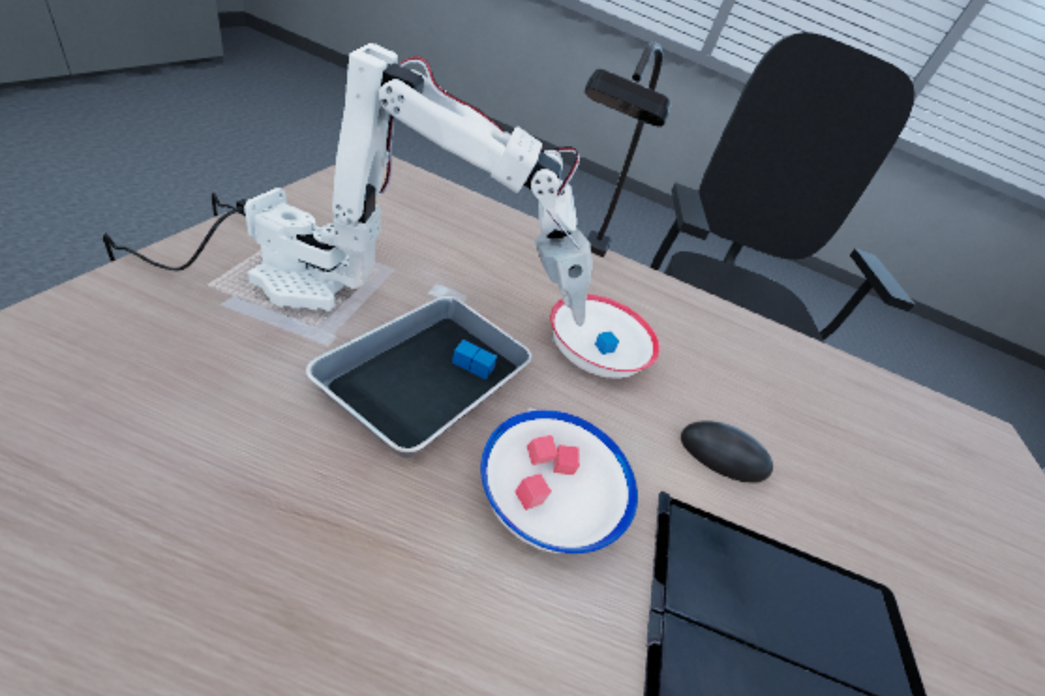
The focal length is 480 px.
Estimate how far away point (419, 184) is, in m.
0.790
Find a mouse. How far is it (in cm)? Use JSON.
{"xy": [751, 462], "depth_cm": 51.4}
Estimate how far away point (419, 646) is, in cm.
32.4
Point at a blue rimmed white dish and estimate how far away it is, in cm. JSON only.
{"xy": [603, 481], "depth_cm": 45.5}
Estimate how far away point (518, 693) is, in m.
0.322
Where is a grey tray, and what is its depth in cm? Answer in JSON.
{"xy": [323, 374], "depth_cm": 44.8}
